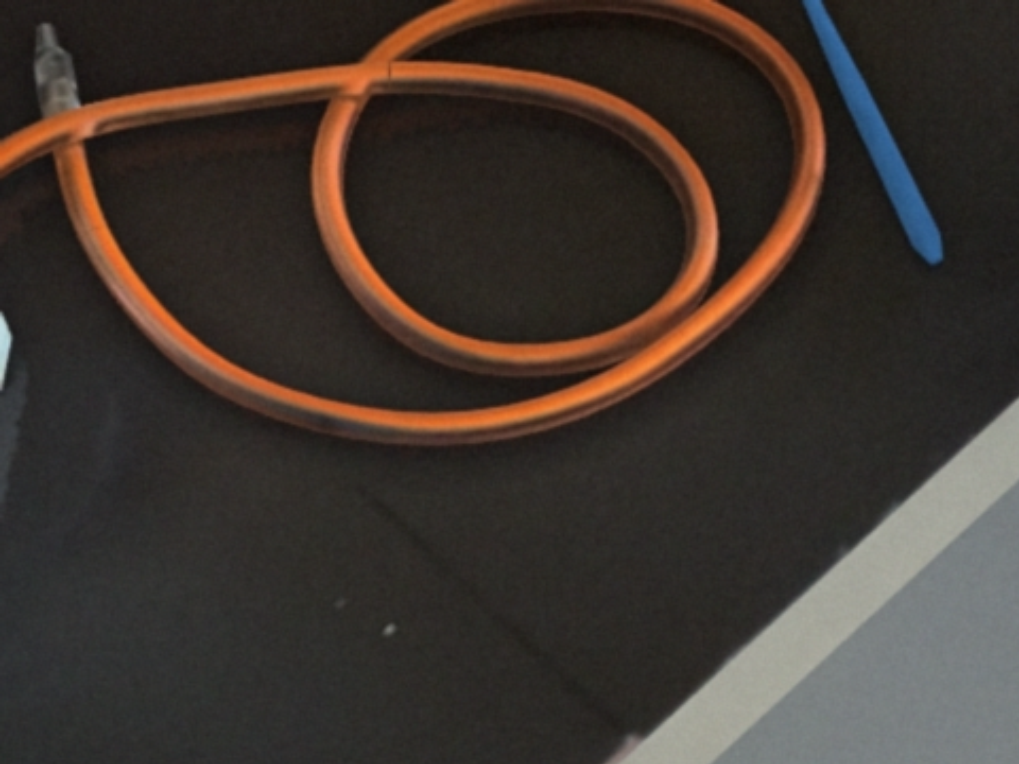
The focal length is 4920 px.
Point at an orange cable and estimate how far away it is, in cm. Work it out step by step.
Pixel: (646, 334)
Opposite edges: (80, 243), (816, 202)
Apparent size = sqrt((816 - 80)**2 + (243 - 202)**2) = 737 px
Actual size ~ 20.9 cm
Distance = focal length * actual size / apparent size = 4920 * 20.9 / 737 = 139.5 cm
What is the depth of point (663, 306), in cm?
137.0
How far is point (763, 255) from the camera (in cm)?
137.4
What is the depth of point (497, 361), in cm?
136.8
